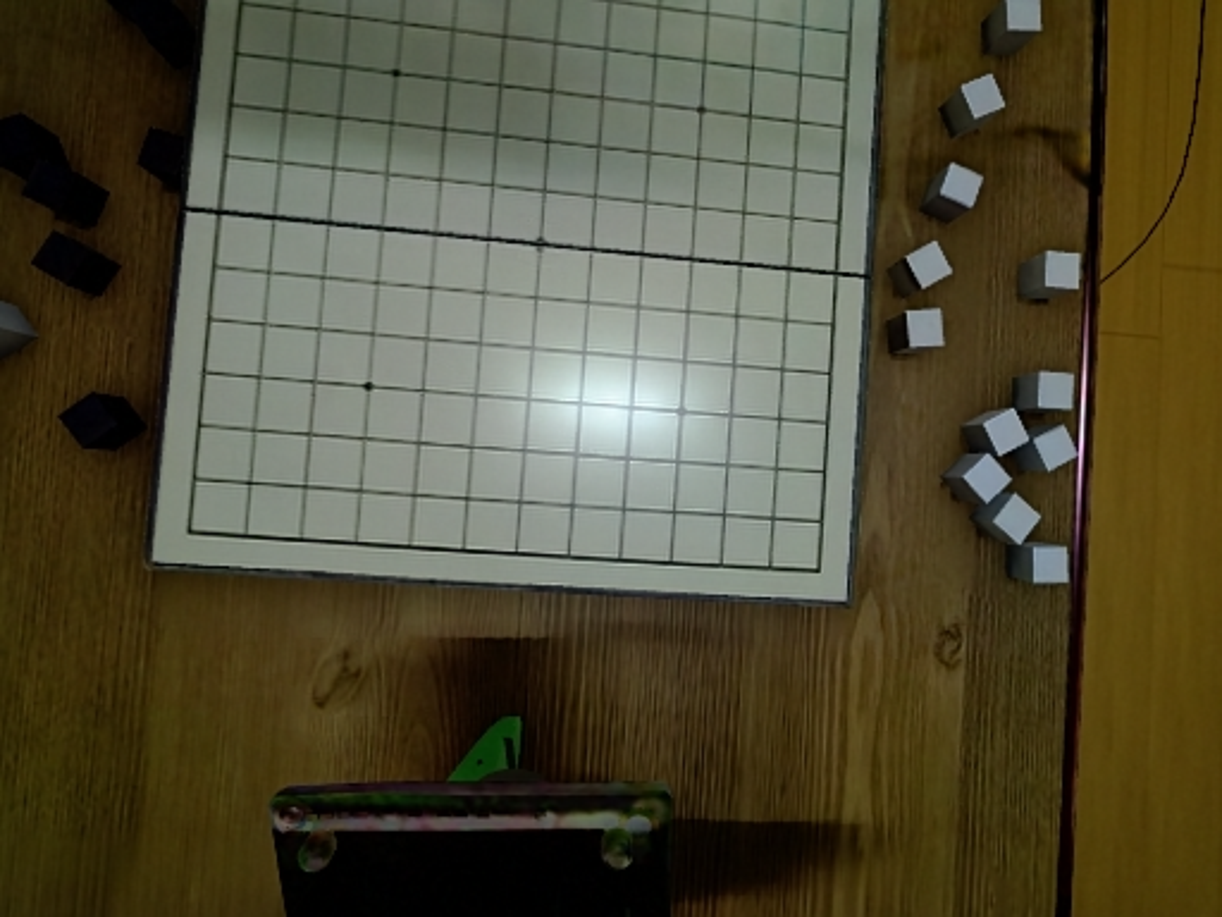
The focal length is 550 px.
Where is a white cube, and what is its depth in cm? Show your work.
Position in the image: (951, 187)
Edges: (928, 183), (973, 203)
Size in pixels = √((973 - 928)² + (203 - 183)²) = 49 px
Actual size ≈ 1.4 cm
Depth = focal length × actual size / size in pixels = 550 × 1.4 / 49 = 15.7 cm
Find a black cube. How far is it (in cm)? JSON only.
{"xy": [101, 419], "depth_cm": 14.4}
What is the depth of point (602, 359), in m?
0.149
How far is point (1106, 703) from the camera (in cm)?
97.0
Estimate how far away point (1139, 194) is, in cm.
100.2
